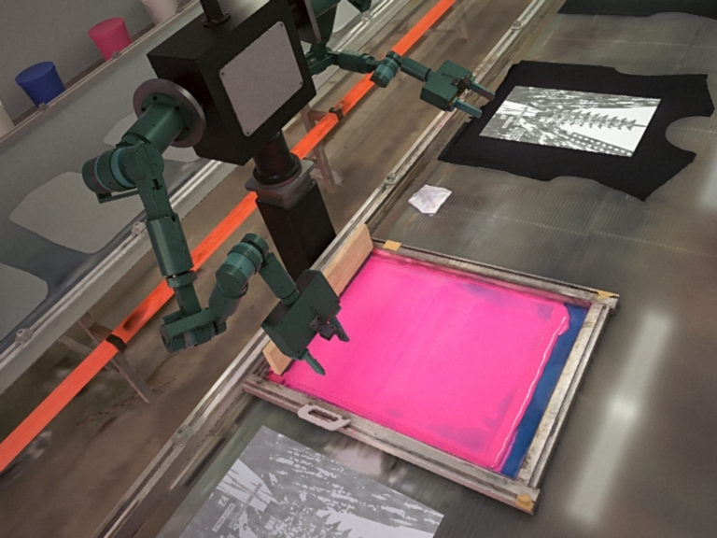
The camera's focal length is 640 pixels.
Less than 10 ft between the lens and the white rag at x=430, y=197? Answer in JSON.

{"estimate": true}

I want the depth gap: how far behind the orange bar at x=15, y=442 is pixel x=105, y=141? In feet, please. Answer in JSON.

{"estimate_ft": 2.4}

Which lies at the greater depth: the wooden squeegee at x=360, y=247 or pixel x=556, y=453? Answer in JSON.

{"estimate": "wooden squeegee at x=360, y=247"}

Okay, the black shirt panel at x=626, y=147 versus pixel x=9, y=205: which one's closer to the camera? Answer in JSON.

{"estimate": "black shirt panel at x=626, y=147"}

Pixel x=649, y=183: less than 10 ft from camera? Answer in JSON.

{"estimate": true}

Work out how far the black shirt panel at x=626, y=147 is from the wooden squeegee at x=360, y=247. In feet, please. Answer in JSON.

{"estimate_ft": 2.9}

